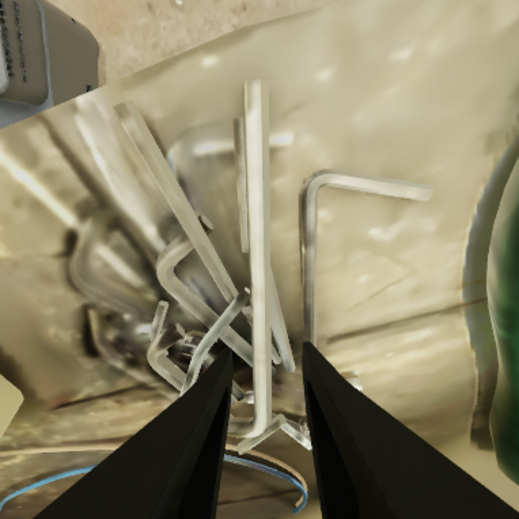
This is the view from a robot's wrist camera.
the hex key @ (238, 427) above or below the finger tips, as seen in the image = below
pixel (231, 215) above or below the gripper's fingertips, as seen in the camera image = above
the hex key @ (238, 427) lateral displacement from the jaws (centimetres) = 1.6 left
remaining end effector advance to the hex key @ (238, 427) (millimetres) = 10
